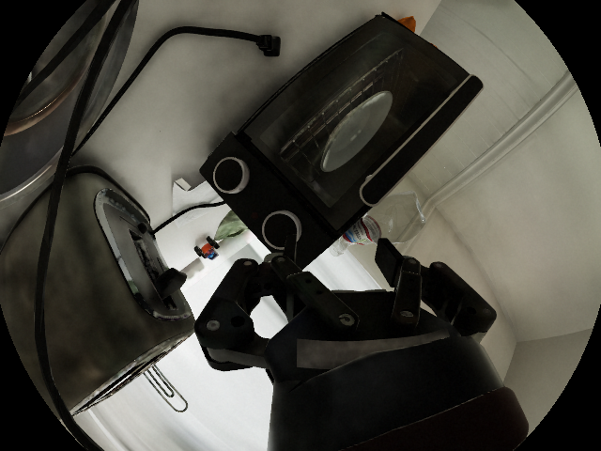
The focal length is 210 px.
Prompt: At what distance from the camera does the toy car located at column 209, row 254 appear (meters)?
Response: roughly 0.460m

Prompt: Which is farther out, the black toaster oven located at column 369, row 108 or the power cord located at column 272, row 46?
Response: the black toaster oven

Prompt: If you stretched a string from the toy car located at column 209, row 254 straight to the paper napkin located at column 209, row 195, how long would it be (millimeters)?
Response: roughly 164mm

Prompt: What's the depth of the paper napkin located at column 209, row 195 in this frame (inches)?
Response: roughly 14.1in

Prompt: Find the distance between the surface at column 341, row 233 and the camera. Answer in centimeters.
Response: roughly 24.0cm

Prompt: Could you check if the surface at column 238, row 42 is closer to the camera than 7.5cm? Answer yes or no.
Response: no

